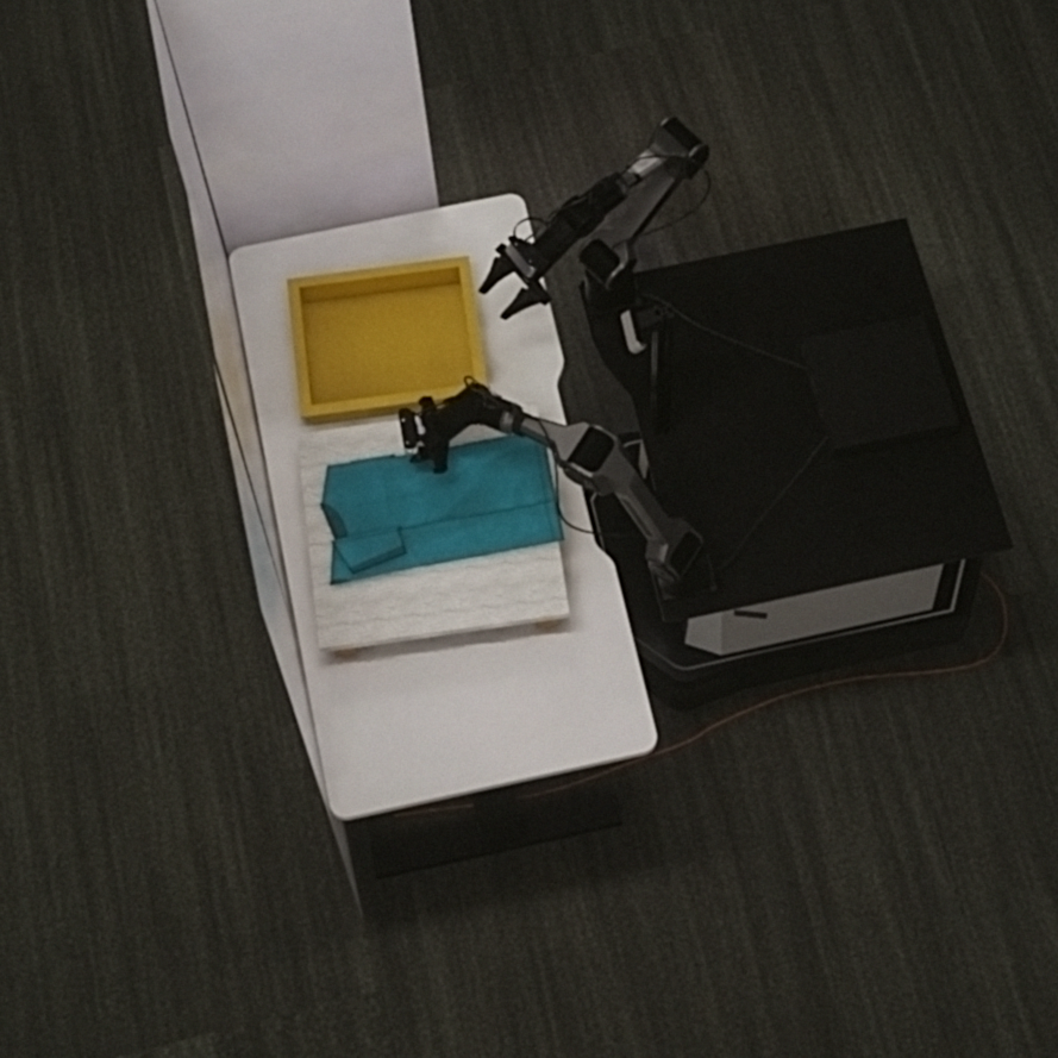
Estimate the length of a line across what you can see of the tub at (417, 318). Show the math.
Actual size ≈ 35.6 cm
Edge pixels: (293, 353), (479, 328)
Size in pixels = √((479 − 293)² + (353 − 328)²) = 188 px
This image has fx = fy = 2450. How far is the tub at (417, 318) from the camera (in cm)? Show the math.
Distance from the camera = focal length × actual size / size in pixels = 2450 × 35.6 / 188 = 463.9 cm
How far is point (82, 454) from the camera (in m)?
5.492
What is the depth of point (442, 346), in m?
4.750
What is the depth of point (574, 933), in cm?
501.6
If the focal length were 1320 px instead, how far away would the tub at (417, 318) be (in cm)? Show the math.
Distance from the camera = focal length × actual size / size in pixels = 1320 × 35.6 / 188 = 250.0 cm
